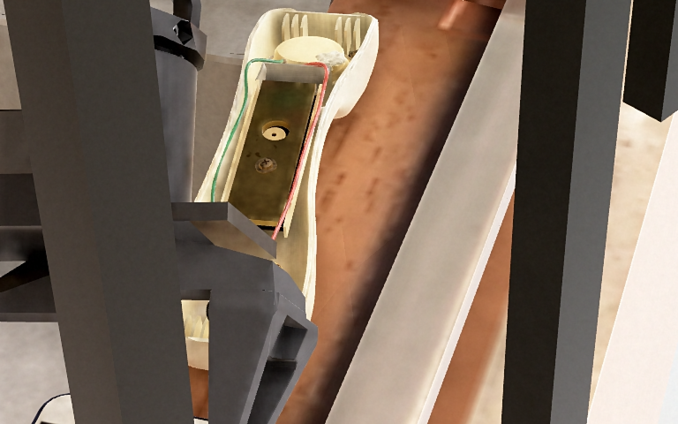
The red wire near column 289, row 200 appears at a camera distance of 65.9 centimeters.
The distance between the lens and the point at column 24, row 186 is 49.2 centimeters.
The point at column 563, row 17 appears at a camera distance of 47.6 centimeters.
